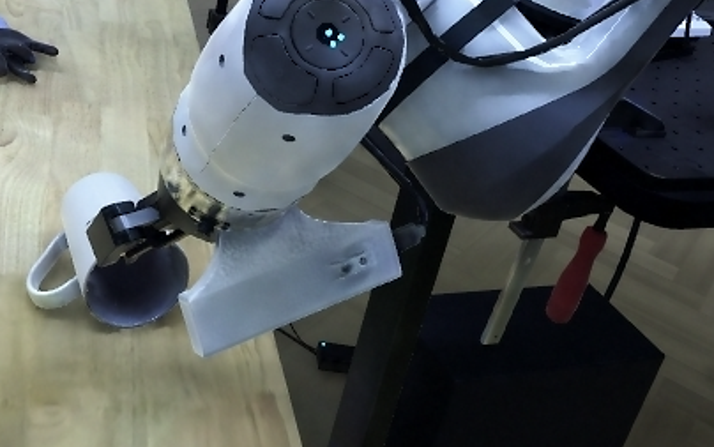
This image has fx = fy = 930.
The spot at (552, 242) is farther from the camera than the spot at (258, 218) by 203 cm.
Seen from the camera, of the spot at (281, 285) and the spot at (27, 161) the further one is the spot at (27, 161).
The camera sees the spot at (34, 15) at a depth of 125 cm.
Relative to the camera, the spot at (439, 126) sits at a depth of 46 cm.
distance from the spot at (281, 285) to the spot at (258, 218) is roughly 5 cm
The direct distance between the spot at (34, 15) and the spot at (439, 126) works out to 95 cm.
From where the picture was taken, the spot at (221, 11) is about 159 cm away.
